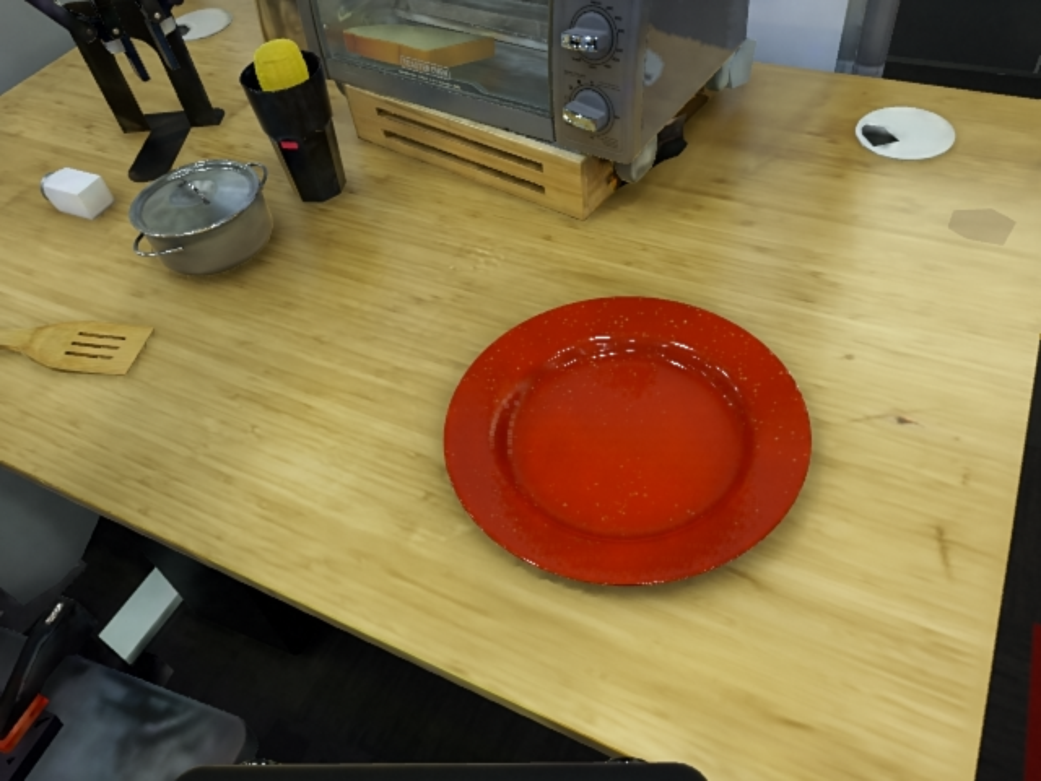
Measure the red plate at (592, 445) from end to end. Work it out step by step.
Real size: about 25.5 cm
Endpoints: (444, 440), (811, 440)
Size in the image = 811 - 444 = 367 px
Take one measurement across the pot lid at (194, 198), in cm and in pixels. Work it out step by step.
Real size: about 12.0 cm
Endpoints: (130, 220), (258, 177)
Size in the image = sqrt((258 - 130)^2 + (220 - 177)^2) = 135 px
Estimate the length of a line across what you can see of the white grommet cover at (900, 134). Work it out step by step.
Real size: about 9.1 cm
Endpoints: (855, 134), (954, 134)
Size in the image = 954 - 855 = 99 px
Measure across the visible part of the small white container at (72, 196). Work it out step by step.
Real size: about 4.5 cm
Endpoints: (72, 214), (82, 172)
Size in the image = sqrt((82 - 72)^2 + (214 - 172)^2) = 43 px
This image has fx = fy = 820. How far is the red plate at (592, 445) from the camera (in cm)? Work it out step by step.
Depth = focal length * real size / size in the image = 820 * 25.5 / 367 = 57.0 cm
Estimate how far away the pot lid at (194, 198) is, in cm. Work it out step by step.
Depth = focal length * real size / size in the image = 820 * 12.0 / 135 = 72.9 cm
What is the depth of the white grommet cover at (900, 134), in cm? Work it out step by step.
Depth = focal length * real size / size in the image = 820 * 9.1 / 99 = 75.4 cm
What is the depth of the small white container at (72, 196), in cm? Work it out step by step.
Depth = focal length * real size / size in the image = 820 * 4.5 / 43 = 85.8 cm
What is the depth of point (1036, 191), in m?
0.736
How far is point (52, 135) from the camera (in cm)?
98.9
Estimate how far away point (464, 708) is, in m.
1.324
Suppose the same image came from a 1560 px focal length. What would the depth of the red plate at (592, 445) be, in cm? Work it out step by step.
Depth = focal length * real size / size in the image = 1560 * 25.5 / 367 = 108.4 cm
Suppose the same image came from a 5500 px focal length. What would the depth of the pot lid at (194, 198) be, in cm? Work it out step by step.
Depth = focal length * real size / size in the image = 5500 * 12.0 / 135 = 488.9 cm
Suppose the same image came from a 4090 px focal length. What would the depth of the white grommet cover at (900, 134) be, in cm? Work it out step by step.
Depth = focal length * real size / size in the image = 4090 * 9.1 / 99 = 375.9 cm
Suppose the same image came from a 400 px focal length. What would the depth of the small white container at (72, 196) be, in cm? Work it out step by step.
Depth = focal length * real size / size in the image = 400 * 4.5 / 43 = 41.9 cm
